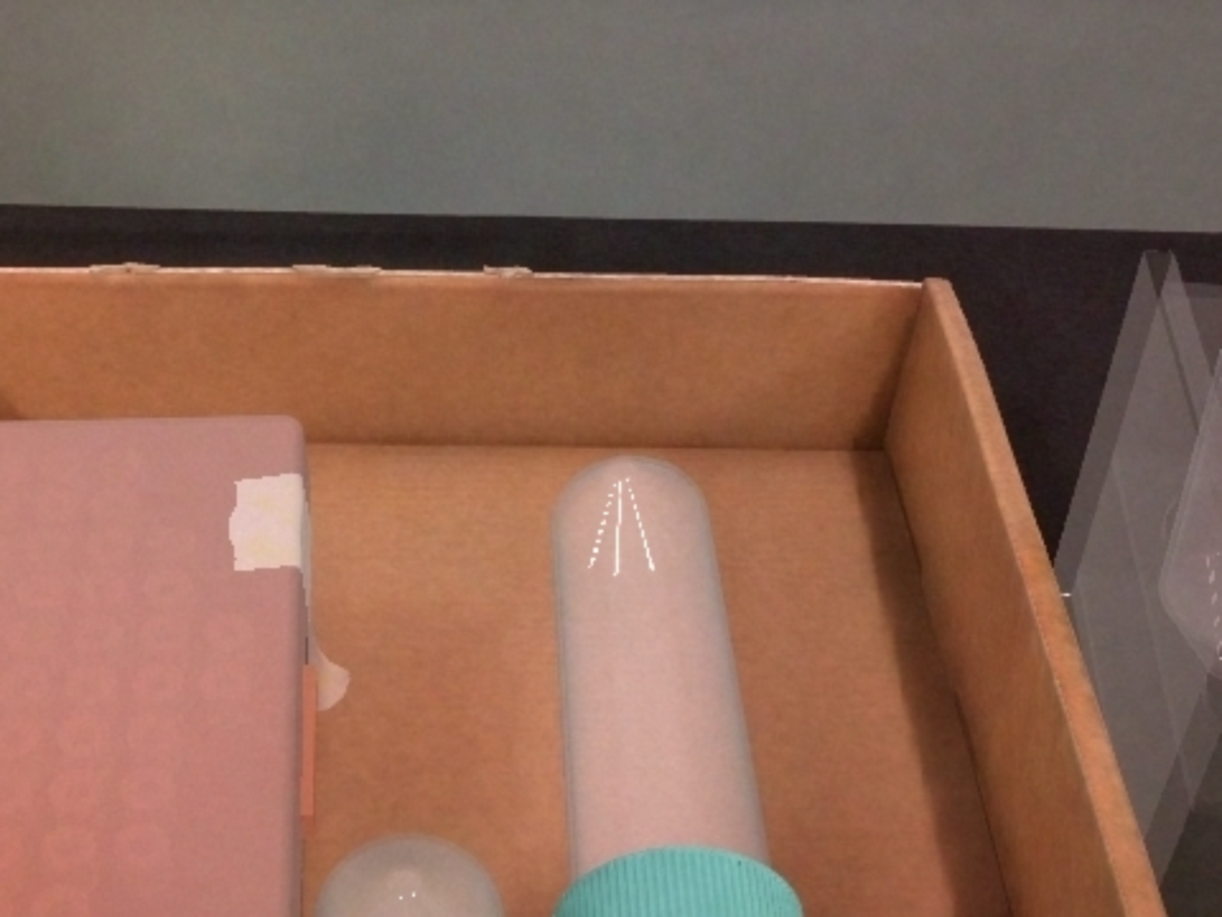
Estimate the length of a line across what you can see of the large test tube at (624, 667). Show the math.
Actual size: about 2.7 cm
Edge pixels: (557, 674), (732, 658)
Size in the image = sqrt((732 - 557)^2 + (674 - 658)^2) = 176 px
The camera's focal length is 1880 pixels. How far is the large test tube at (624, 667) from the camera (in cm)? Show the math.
Depth = focal length * actual size / size in the image = 1880 * 2.7 / 176 = 28.8 cm
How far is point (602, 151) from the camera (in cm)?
74.0
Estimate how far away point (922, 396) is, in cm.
34.2
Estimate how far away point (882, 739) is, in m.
0.31
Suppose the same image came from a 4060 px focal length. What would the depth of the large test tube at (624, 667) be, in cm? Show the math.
Depth = focal length * actual size / size in the image = 4060 * 2.7 / 176 = 62.3 cm
